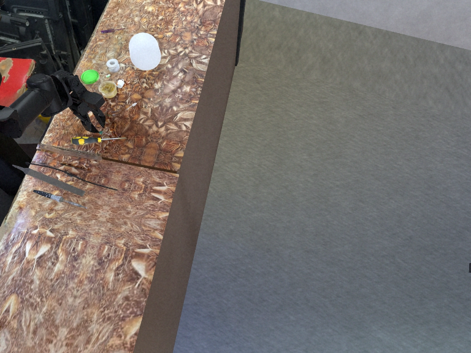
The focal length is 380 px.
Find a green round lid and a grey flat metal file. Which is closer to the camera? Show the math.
Green round lid: at (86, 78), depth ≈ 164.5 cm
Grey flat metal file: at (32, 174), depth ≈ 144.6 cm
Comparison: 144.6 < 164.5
Answer: grey flat metal file
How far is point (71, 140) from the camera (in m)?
1.469
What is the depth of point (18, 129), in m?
1.098
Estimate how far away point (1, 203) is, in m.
2.168
